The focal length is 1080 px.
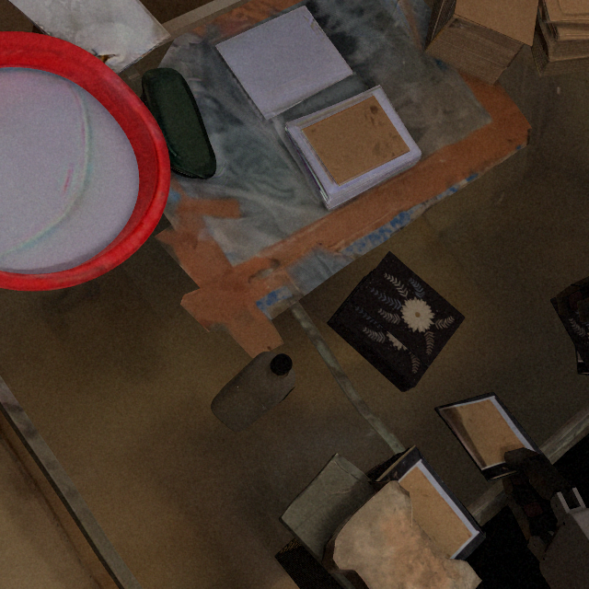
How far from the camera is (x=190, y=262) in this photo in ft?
5.791

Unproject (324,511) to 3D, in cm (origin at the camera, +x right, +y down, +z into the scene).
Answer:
(4.2, 30.7, 153.1)

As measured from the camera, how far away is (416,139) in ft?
6.573

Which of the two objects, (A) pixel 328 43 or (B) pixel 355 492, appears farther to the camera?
(A) pixel 328 43

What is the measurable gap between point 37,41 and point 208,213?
384 mm

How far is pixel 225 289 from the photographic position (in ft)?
5.805

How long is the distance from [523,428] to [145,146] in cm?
77.2

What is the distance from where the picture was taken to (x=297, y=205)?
6.134 feet

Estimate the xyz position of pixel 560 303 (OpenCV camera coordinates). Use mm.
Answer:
(449, 15, 1827)

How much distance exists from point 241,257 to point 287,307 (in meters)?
0.114

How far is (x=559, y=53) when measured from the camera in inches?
83.69

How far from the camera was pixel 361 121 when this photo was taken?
1.925 m

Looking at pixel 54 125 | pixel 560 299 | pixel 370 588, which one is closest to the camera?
pixel 370 588

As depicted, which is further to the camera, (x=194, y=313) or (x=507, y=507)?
(x=507, y=507)

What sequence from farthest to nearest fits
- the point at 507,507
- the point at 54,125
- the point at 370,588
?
the point at 507,507 > the point at 54,125 > the point at 370,588

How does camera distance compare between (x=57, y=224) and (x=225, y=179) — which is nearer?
(x=57, y=224)

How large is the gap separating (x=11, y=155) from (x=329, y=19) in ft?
2.276

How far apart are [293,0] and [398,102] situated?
273 mm

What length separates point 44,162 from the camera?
5.493 ft

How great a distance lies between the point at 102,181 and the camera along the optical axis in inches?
66.64

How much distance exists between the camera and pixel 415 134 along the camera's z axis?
200.6 centimetres

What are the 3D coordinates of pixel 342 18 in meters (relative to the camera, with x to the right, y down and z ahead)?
(0.091, -0.521, 2.040)

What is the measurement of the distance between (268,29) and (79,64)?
1.345 ft
